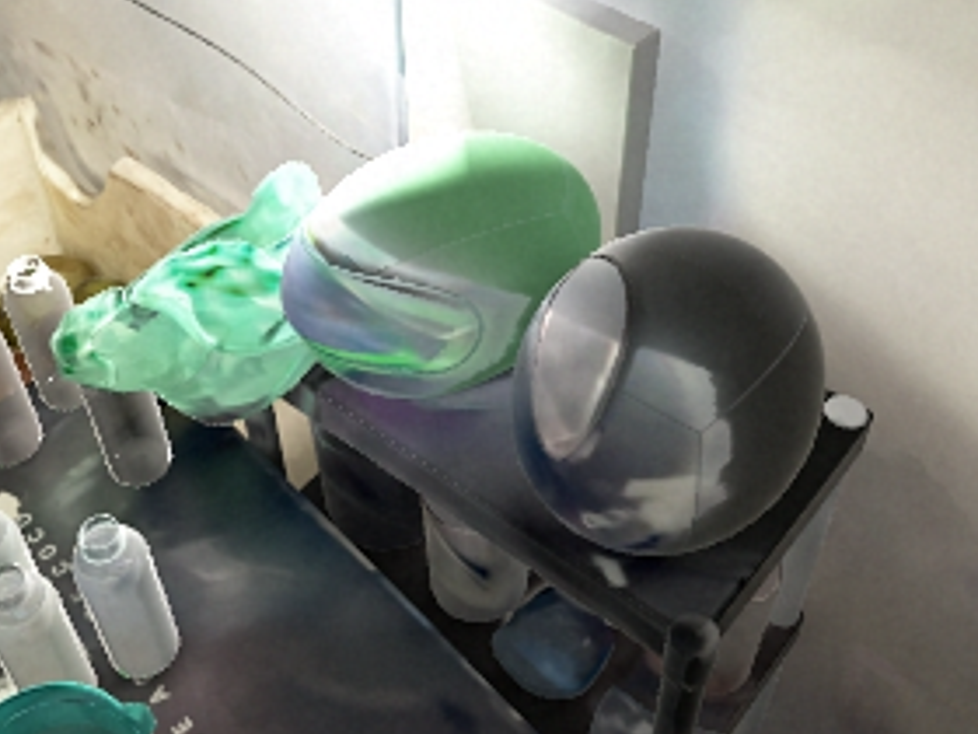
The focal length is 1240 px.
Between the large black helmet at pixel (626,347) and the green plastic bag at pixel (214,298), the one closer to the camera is the large black helmet.
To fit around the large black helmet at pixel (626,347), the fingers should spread 10.4in.
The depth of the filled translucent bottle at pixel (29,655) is 41.4in.
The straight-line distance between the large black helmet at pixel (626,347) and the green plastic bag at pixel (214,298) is 16.3in.
